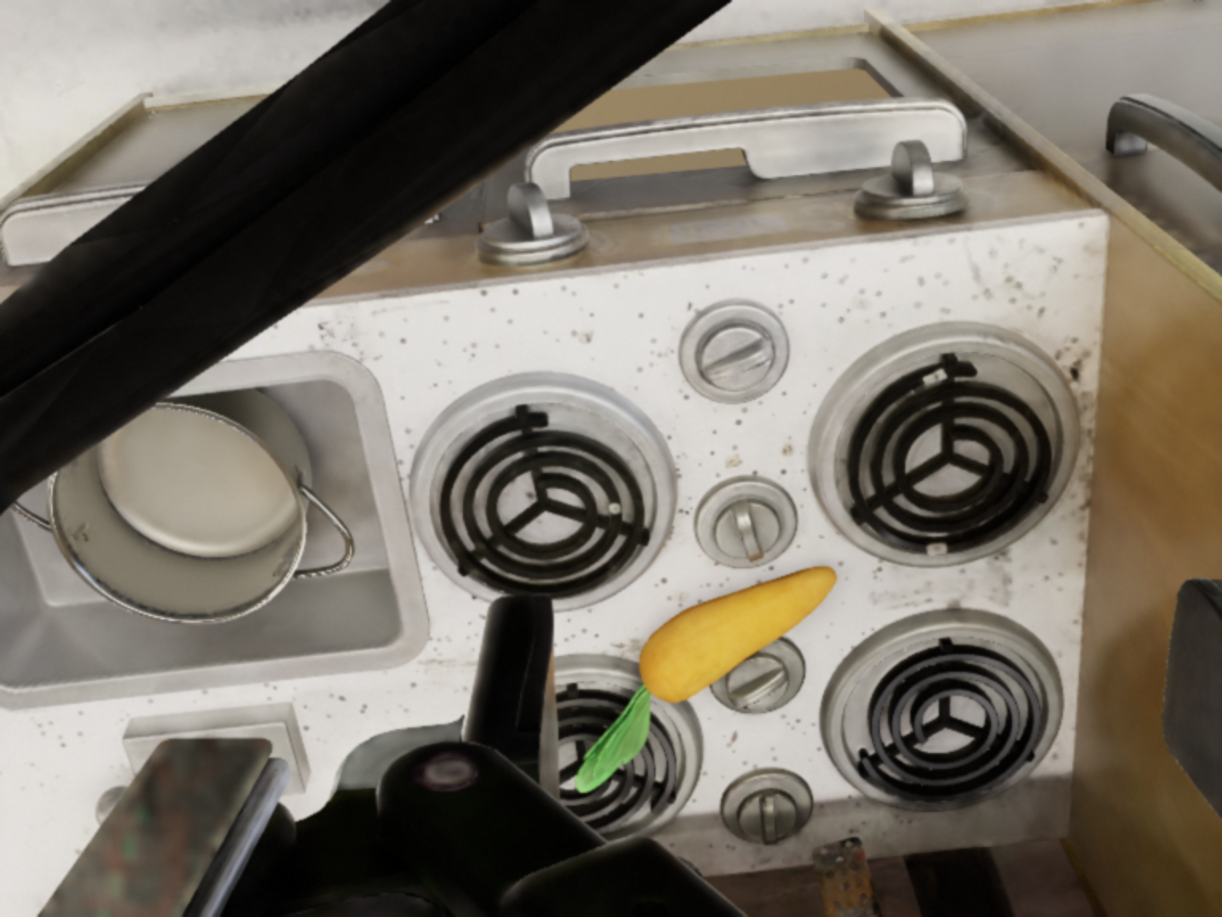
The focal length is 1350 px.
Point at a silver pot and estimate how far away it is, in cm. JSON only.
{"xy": [198, 462], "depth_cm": 74.3}
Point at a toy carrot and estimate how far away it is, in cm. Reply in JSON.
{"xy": [669, 669], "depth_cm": 69.2}
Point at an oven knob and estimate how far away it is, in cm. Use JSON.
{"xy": [906, 179], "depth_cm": 66.3}
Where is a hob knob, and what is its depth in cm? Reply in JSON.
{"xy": [753, 819], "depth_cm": 77.4}
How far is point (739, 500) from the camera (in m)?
0.68
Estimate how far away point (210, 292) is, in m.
0.06
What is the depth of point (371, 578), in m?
0.77
